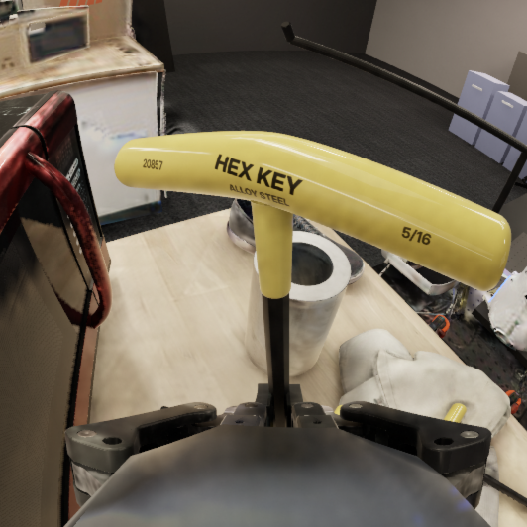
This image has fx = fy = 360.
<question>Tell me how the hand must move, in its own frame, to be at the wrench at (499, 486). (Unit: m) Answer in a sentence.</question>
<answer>I can touch the wrench at (499, 486) with my fingertips by moving 0.260 m to the right, 0.187 m down and 0.162 m forward.</answer>
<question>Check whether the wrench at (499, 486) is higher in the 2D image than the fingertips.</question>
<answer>No.</answer>
